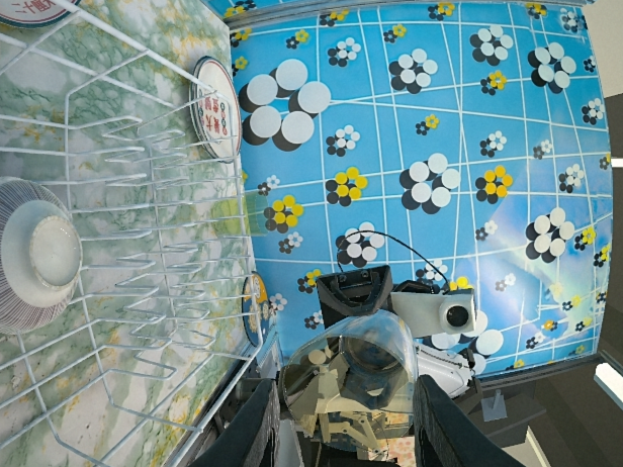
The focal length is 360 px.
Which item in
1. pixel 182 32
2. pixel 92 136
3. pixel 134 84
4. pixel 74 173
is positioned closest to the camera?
pixel 74 173

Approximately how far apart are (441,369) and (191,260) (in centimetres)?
41.1

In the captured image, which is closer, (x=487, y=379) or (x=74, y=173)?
(x=74, y=173)

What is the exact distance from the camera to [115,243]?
0.358 meters

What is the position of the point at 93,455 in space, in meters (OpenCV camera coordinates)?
(-0.217, 0.221, 0.258)

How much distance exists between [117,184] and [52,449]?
0.266m

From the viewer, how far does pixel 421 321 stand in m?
0.323

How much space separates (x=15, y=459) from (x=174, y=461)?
13.8 centimetres

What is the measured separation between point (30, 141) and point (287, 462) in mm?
935

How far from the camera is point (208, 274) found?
58.2 cm

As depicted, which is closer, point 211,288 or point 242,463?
point 242,463

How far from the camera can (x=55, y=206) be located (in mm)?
200

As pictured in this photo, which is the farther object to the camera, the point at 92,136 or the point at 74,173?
the point at 92,136

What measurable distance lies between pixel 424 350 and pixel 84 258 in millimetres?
452

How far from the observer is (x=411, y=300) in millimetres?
326

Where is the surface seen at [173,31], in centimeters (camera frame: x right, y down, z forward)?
(-22.9, -32.1, 48.1)

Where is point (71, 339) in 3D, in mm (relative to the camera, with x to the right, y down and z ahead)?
(-226, 102, 272)

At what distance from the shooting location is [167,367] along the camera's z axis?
1.014 feet

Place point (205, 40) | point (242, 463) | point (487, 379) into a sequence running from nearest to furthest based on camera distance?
point (242, 463) < point (205, 40) < point (487, 379)

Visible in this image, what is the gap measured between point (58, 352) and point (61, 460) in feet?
0.334

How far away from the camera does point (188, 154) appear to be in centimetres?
54.1

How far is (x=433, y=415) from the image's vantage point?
0.071m

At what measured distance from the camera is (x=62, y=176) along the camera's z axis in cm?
28.0
